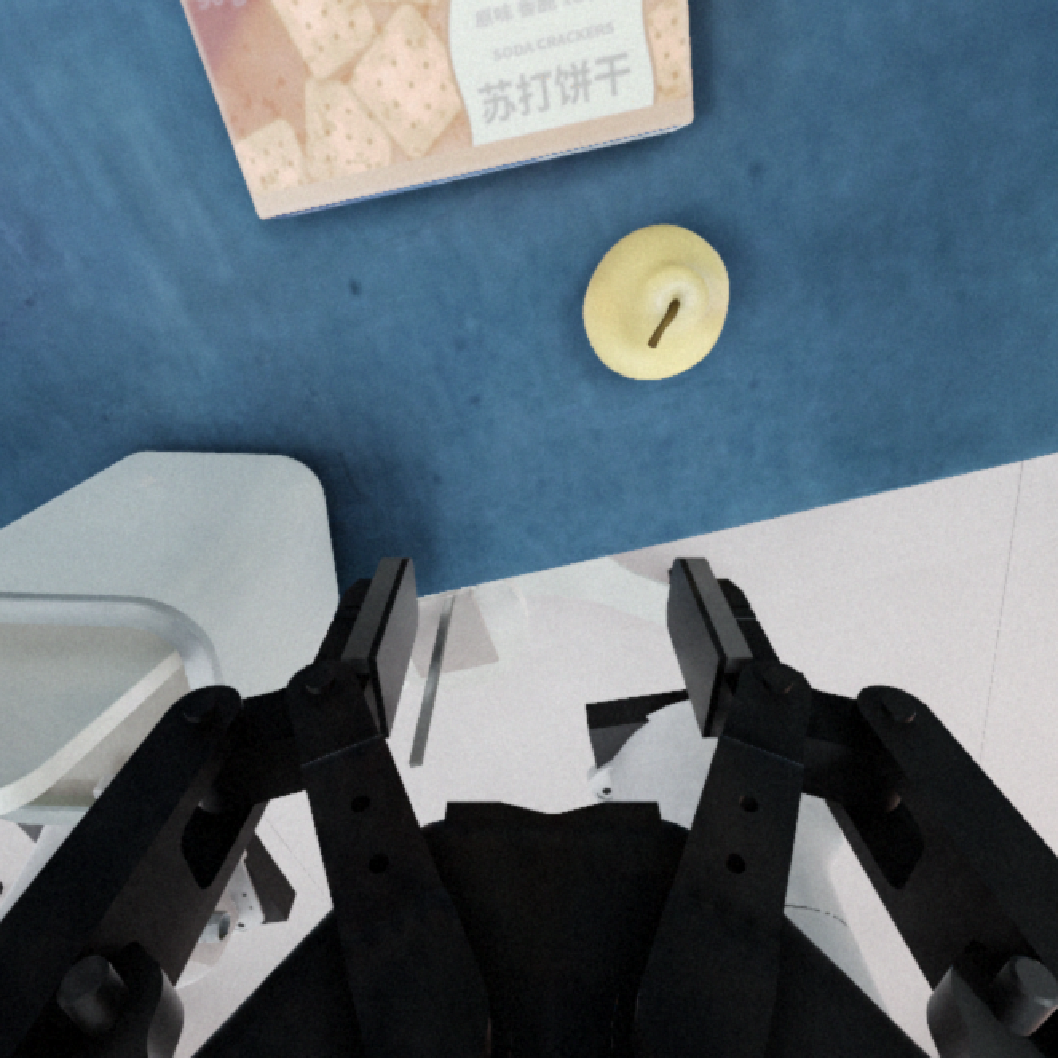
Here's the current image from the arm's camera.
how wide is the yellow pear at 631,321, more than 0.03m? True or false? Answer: True.
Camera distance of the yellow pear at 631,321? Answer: Around 0.262m.
